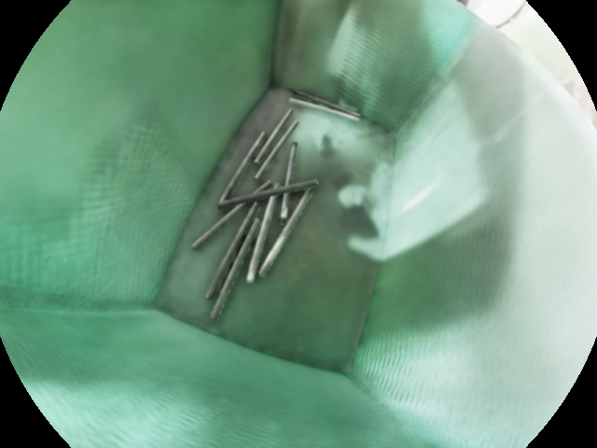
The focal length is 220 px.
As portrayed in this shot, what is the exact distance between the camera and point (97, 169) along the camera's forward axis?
6.7 cm

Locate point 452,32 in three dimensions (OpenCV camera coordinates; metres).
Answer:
(0.147, -0.183, 0.114)

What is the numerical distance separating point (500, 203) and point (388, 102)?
0.194 m

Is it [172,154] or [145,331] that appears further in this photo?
[172,154]

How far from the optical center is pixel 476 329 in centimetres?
6.8

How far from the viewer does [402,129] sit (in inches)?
9.14

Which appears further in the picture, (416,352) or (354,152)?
(354,152)

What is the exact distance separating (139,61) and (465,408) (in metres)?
0.209

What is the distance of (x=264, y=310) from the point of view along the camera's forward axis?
160mm

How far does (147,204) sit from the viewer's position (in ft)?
0.373

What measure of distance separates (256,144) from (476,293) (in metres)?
0.208

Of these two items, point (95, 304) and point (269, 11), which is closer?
point (95, 304)

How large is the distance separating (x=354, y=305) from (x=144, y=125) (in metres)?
0.194

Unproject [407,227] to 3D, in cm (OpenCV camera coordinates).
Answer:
(8.8, 0.3, 16.4)

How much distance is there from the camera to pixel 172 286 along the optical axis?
0.499 feet

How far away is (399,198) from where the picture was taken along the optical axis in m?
0.193

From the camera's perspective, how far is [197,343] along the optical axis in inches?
4.40

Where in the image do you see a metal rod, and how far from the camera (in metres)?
(291, 128), 0.215 metres
